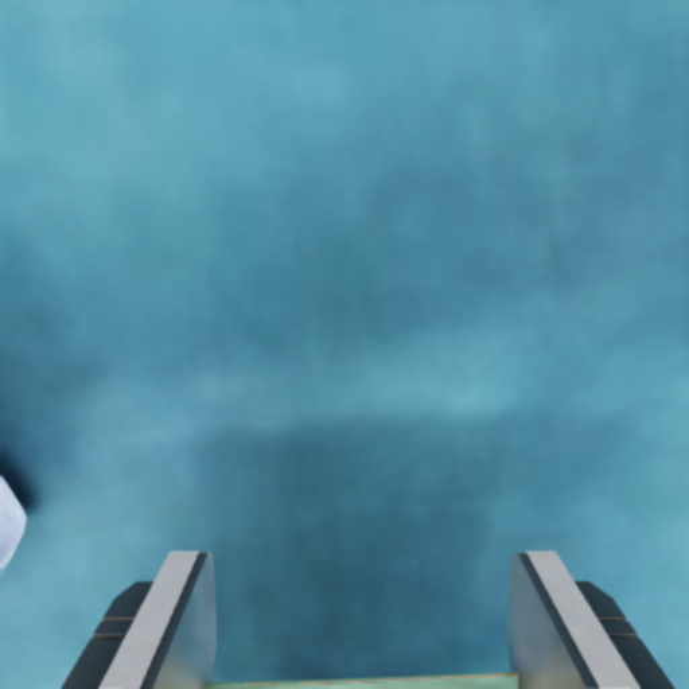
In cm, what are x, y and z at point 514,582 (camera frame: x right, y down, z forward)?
(2.9, 4.1, 11.9)

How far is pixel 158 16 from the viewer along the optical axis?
5.84 inches

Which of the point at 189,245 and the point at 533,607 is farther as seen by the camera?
the point at 189,245

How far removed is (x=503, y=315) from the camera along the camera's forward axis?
164 mm

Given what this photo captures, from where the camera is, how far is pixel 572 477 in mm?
174

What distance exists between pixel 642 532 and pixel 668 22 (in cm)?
12.0

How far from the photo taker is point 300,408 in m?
0.170

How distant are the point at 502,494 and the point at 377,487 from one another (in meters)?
0.031

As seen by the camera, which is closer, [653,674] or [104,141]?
[653,674]

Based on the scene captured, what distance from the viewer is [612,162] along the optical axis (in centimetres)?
15.6

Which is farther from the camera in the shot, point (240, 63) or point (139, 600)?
point (240, 63)

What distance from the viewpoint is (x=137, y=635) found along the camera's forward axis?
3.76 inches

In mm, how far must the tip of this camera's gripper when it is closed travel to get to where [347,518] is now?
57

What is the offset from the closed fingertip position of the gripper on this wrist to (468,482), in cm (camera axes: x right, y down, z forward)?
(2.8, -1.1, 5.5)

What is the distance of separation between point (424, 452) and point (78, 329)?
88mm

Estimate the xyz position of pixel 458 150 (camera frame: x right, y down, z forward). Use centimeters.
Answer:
(2.5, -4.3, 15.5)

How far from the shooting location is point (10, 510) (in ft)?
0.533

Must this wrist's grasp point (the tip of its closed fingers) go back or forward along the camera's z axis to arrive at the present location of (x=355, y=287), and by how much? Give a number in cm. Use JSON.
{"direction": "forward", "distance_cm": 4.2}

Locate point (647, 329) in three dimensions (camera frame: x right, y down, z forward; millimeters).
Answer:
(72, -4, 165)

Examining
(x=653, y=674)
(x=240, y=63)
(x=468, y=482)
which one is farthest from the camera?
(x=468, y=482)

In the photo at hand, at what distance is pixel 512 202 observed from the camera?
0.158 meters

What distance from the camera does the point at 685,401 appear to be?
170 millimetres

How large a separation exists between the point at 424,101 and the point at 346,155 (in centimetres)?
2.0

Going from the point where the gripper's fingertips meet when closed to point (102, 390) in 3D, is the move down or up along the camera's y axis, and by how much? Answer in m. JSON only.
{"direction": "up", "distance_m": 0.035}

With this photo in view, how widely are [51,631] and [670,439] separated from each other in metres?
0.167

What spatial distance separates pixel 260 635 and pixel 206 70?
141 millimetres

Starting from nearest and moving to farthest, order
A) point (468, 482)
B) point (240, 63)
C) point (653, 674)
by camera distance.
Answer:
point (653, 674) → point (240, 63) → point (468, 482)
